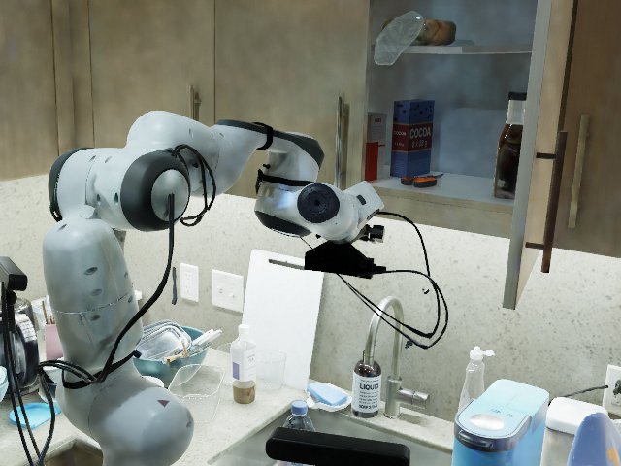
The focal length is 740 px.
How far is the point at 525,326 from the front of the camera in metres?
1.781

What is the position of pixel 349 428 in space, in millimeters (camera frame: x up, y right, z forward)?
(-520, 105, 1964)

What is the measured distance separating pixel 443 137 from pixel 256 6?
0.542 m

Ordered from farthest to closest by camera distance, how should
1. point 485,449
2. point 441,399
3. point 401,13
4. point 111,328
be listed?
point 441,399 → point 401,13 → point 485,449 → point 111,328

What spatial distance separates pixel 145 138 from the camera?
103.3cm

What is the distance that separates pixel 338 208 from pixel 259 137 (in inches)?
7.03

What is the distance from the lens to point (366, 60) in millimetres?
1540

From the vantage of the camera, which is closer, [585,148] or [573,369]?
[585,148]

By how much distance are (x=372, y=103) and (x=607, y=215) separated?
72.1 centimetres

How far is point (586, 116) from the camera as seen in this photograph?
1.299m

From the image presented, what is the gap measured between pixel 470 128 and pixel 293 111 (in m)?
0.430

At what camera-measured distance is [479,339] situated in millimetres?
1851

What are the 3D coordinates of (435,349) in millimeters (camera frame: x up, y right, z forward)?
(-302, 325, 1923)

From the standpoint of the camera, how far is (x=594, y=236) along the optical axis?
1368 millimetres

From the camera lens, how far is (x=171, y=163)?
0.964 meters

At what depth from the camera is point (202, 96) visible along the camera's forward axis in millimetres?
1791

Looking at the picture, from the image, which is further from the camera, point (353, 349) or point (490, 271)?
point (353, 349)
